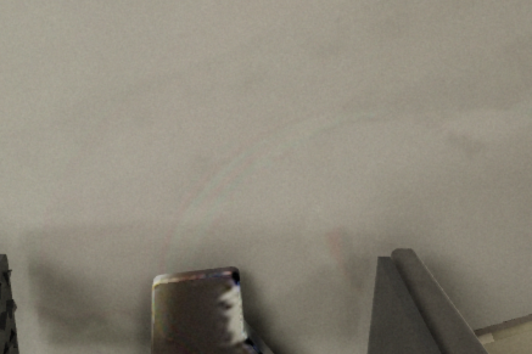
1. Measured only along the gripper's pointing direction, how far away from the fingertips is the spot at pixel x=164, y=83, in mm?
5 mm
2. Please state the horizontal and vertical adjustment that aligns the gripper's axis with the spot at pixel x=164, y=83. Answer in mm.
Left: 4 mm, up: 40 mm
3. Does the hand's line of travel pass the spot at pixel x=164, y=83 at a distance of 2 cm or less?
No
